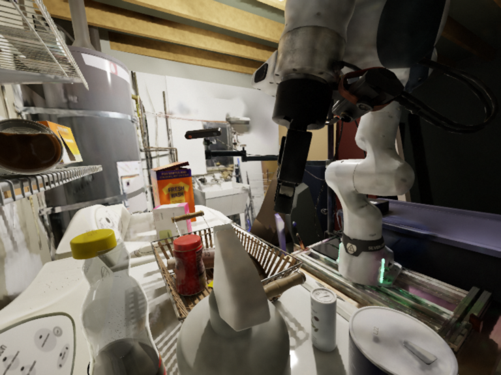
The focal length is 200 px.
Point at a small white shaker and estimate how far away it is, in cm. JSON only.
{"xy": [324, 302], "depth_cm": 31.1}
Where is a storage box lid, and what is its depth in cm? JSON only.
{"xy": [462, 221], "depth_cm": 77.8}
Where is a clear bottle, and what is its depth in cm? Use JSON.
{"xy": [128, 326], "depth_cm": 20.8}
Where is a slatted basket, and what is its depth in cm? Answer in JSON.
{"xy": [283, 284], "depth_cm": 29.5}
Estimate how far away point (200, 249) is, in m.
0.467
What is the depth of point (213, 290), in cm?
14.7
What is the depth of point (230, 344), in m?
0.126
